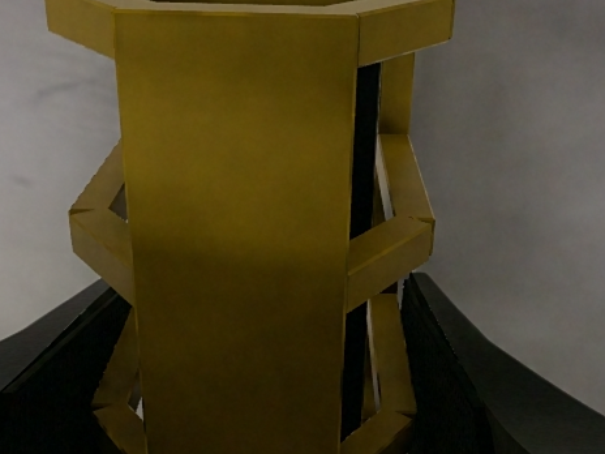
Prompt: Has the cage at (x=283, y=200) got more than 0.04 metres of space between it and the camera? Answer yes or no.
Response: Yes

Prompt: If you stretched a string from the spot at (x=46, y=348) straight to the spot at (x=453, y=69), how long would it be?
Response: Around 0.094 metres, point to point.

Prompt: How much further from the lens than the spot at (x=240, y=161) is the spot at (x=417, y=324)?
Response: About 0.043 metres further away.

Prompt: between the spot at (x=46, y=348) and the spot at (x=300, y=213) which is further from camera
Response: The spot at (x=46, y=348) lies farther out.

